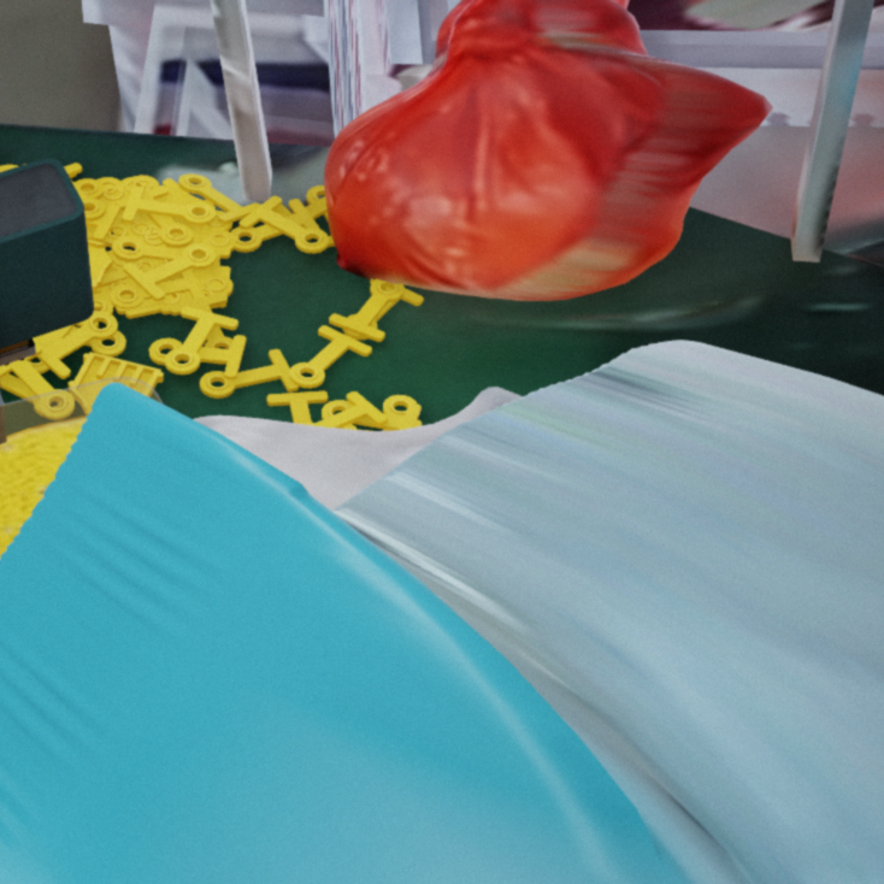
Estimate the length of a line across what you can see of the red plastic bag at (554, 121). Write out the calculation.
Physical size ≈ 20.2 cm
Edge pixels: (435, 290), (631, 14)
Size in pixels = √((631 - 435)² + (290 - 14)²) = 339 px
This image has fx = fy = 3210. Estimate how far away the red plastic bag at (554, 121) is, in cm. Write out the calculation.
Depth = focal length · physical size / size in pixels = 3210 · 20.2 / 339 = 191.3 cm
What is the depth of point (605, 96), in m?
1.838
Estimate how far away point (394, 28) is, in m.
2.104
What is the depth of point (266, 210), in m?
1.927
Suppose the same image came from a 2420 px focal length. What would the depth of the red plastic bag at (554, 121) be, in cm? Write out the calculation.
Depth = focal length · physical size / size in pixels = 2420 · 20.2 / 339 = 144.2 cm
